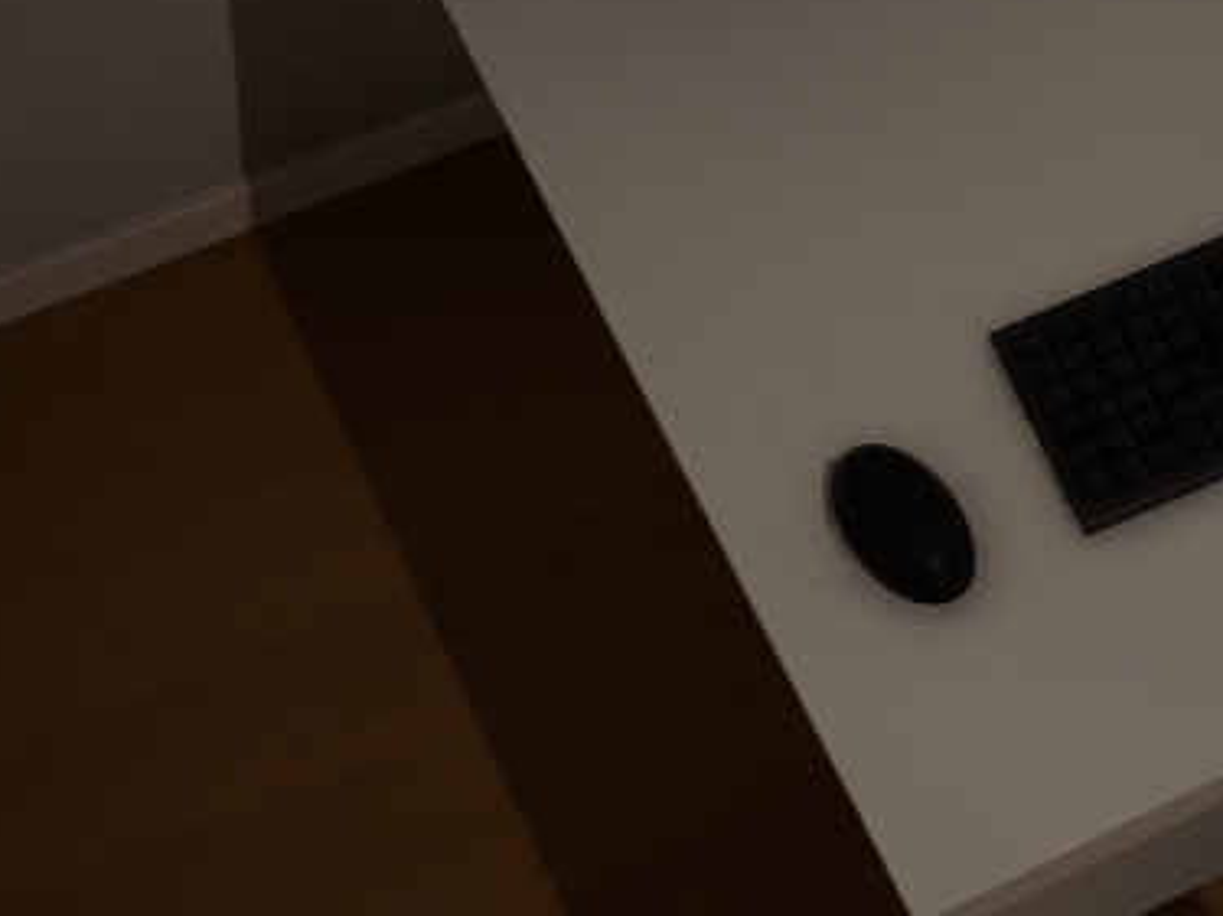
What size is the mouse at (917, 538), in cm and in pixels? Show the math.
Actual span: about 10.2 cm
Edges: (838, 459), (968, 589)
Span in the image = sqrt((968 - 838)^2 + (589 - 459)^2) = 184 px
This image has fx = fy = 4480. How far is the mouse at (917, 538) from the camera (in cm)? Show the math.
Distance from the camera = focal length * actual span / span in the image = 4480 * 10.2 / 184 = 248.3 cm
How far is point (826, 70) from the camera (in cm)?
253.7
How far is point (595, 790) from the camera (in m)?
3.13
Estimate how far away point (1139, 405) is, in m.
2.36
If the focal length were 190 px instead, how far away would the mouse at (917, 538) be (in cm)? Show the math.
Distance from the camera = focal length * actual span / span in the image = 190 * 10.2 / 184 = 10.5 cm
